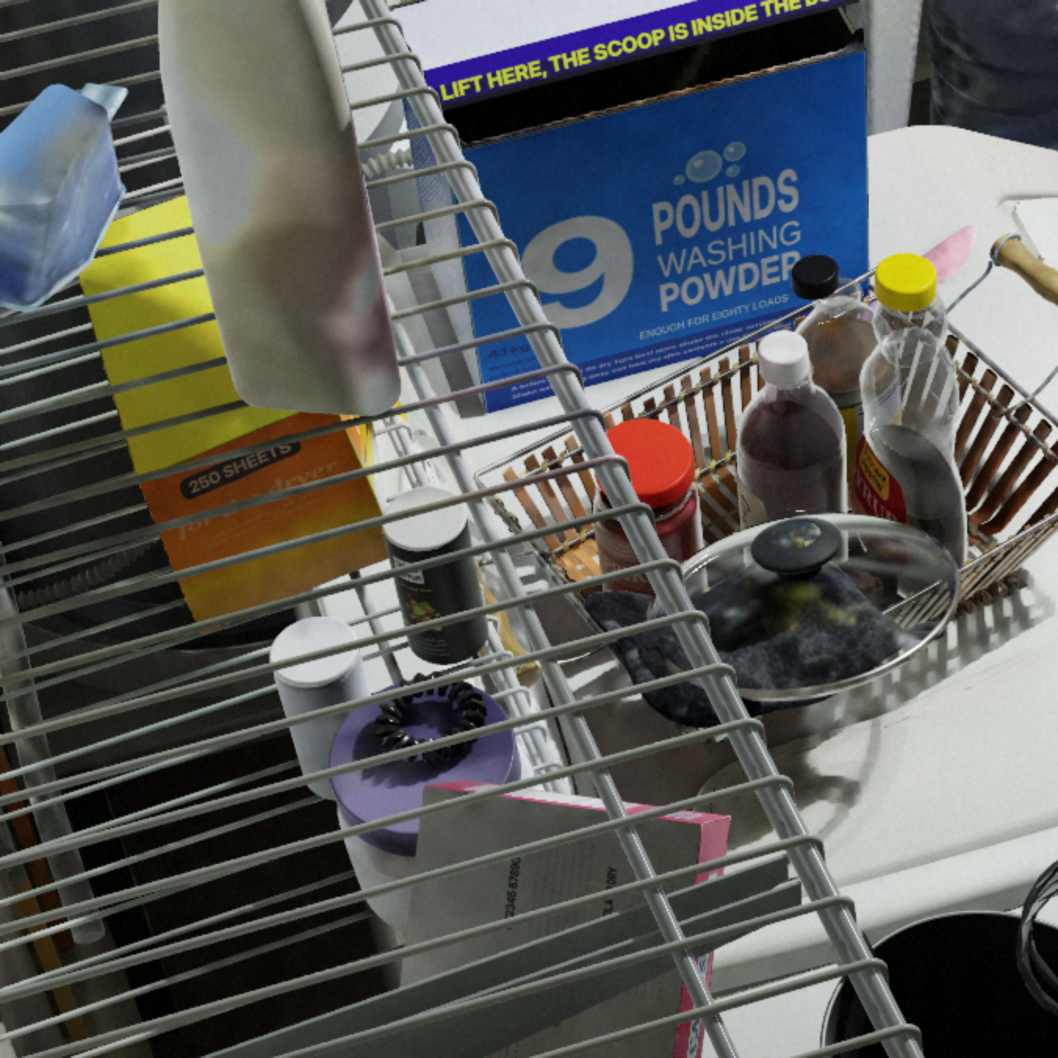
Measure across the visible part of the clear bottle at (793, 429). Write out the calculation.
Actual size ≈ 6.6 cm
Edges: (737, 429), (844, 429)
Size in pixels = 844 - 737 = 107 px
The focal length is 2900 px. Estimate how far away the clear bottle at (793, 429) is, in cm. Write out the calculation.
Distance = focal length · actual size / size in pixels = 2900 · 6.6 / 107 = 178.9 cm
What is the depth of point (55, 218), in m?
1.06
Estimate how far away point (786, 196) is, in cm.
193.9
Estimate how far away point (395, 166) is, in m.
2.21
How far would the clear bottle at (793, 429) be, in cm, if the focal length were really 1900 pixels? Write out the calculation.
Distance = focal length · actual size / size in pixels = 1900 · 6.6 / 107 = 117.2 cm
